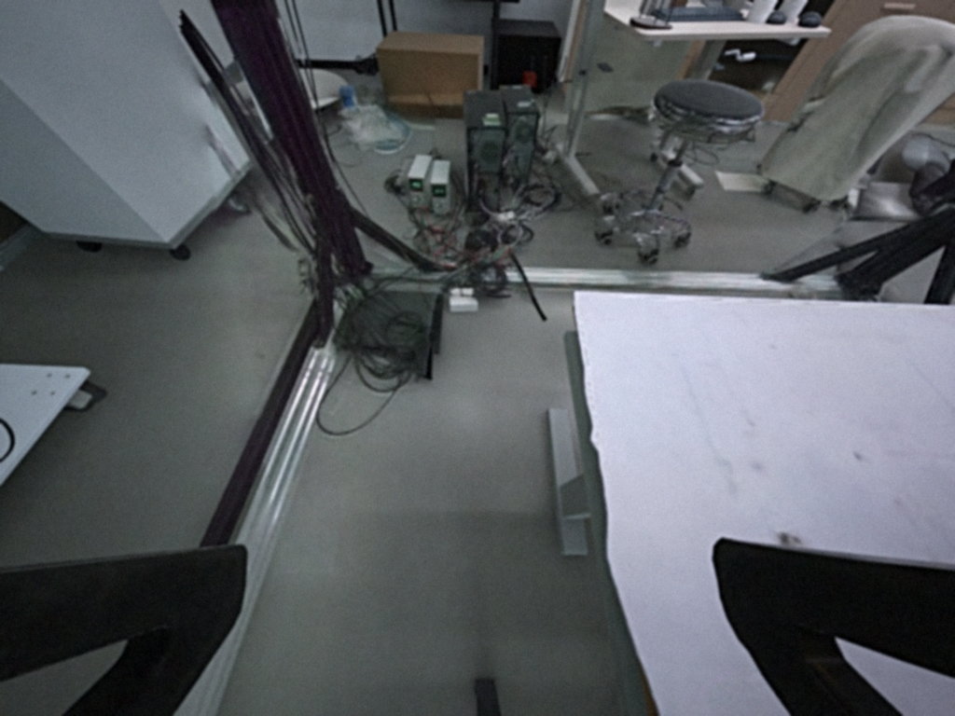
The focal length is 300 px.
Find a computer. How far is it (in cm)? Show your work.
Pixel: (482, 189)
Opposite edges: (464, 151), (503, 151)
Apparent size = 503 - 464 = 39 px
True size ≈ 17.3 cm
Distance = focal length × true size / apparent size = 300 × 17.3 / 39 = 133.1 cm
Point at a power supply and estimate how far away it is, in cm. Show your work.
Pixel: (443, 196)
Opposite edges: (441, 160), (441, 214)
Apparent size = 214 - 160 = 54 px
True size ≈ 26.8 cm
Distance = focal length × true size / apparent size = 300 × 26.8 / 54 = 148.9 cm
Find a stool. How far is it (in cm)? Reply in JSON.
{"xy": [685, 117], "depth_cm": 96.5}
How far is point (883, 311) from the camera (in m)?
0.47
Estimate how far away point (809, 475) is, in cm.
33.4
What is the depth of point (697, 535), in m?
0.30
